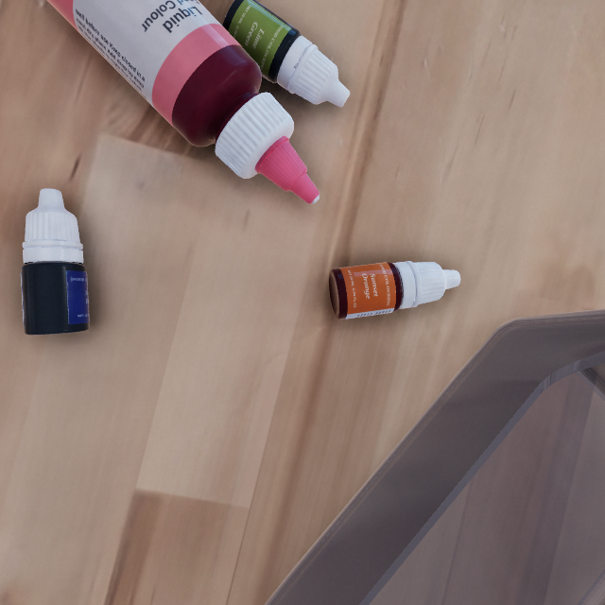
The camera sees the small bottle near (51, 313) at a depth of 13.2 centimeters.
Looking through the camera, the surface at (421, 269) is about 14.9 centimeters away.
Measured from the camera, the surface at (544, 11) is 17.2 centimeters away.
